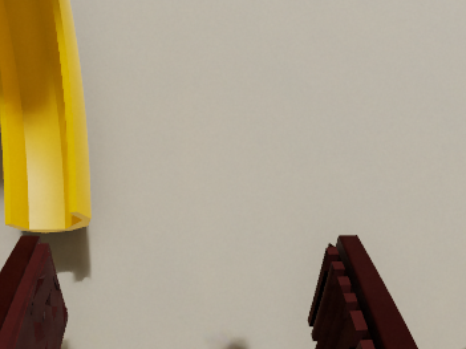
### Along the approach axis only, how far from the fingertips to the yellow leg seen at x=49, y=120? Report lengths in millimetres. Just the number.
55

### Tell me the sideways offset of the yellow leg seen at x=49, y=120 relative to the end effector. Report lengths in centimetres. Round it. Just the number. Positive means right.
-4

